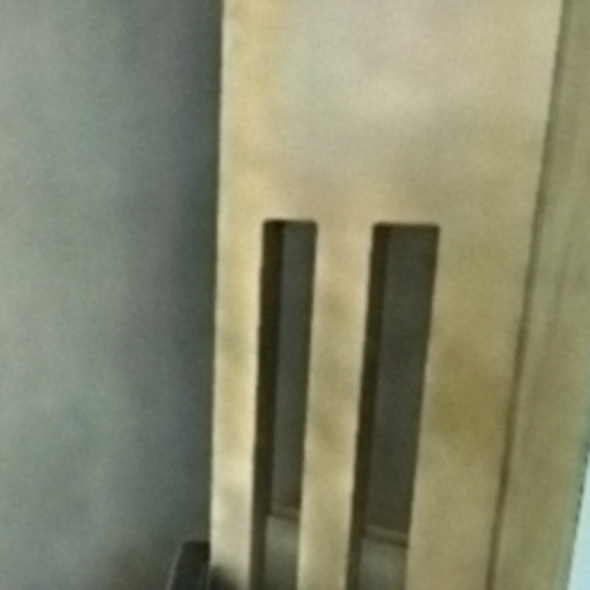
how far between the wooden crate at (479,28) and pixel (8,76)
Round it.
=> 7 cm
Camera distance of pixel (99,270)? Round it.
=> 14 cm
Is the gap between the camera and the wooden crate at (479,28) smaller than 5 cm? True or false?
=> False
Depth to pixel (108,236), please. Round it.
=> 14 cm
